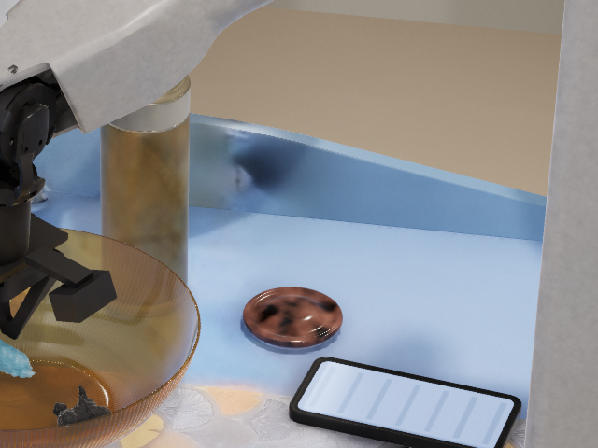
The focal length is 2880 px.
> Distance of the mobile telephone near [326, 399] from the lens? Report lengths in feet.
~7.1 ft
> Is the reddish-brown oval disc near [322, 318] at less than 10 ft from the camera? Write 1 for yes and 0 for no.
1
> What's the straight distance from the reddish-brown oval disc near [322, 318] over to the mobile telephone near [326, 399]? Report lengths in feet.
~0.3 ft
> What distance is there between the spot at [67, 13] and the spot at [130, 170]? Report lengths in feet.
~0.7 ft
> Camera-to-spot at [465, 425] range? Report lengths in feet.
~7.0 ft
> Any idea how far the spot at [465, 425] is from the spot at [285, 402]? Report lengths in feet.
~0.5 ft
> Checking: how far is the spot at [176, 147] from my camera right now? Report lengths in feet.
~7.2 ft
